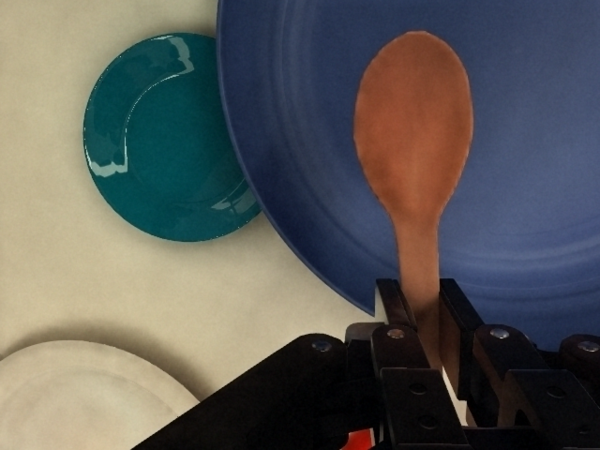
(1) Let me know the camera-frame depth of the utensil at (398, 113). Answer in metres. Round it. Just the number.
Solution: 0.16
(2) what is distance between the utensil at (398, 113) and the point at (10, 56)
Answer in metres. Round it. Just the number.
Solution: 0.22
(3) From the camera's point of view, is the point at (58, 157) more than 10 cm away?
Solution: yes
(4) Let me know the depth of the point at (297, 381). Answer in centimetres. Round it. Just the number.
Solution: 11
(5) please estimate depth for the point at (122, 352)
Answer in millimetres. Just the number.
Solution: 275
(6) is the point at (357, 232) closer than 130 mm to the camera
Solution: no
